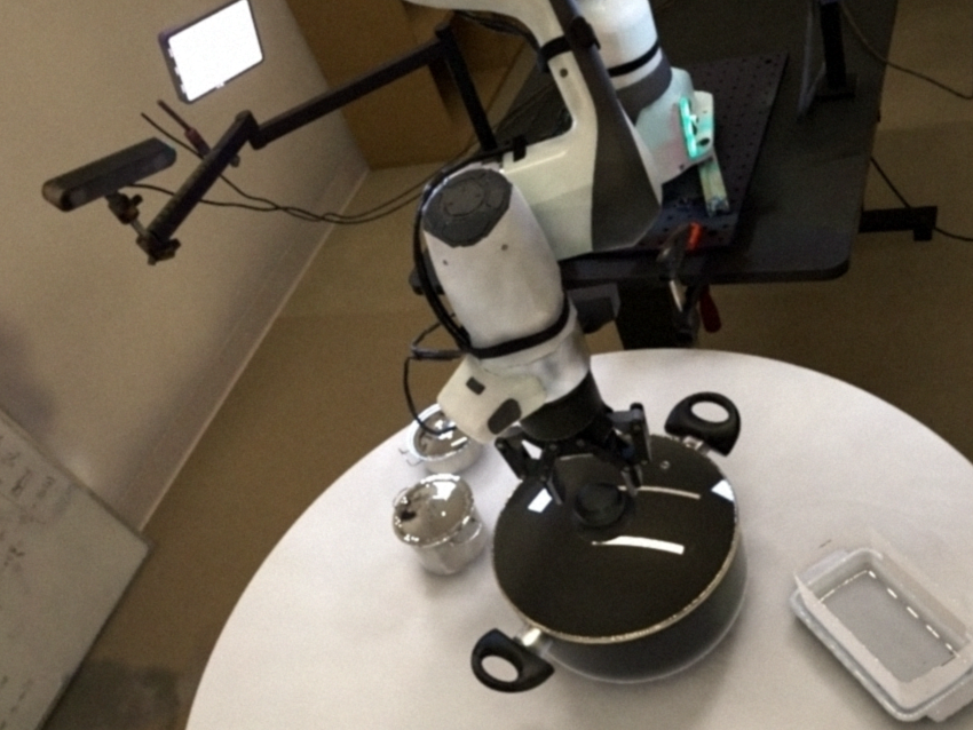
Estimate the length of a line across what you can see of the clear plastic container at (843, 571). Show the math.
Real size ≈ 9.5 cm
Edges: (847, 650), (926, 575)
Size in the image = √((926 - 847)² + (650 - 575)²) = 109 px
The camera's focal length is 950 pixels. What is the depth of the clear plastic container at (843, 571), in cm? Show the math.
Distance = focal length × real size / size in the image = 950 × 9.5 / 109 = 82.8 cm
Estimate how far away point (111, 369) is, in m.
2.41
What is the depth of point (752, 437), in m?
1.08
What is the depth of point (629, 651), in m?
0.85
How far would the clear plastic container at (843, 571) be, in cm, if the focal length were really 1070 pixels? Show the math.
Distance = focal length × real size / size in the image = 1070 × 9.5 / 109 = 93.3 cm
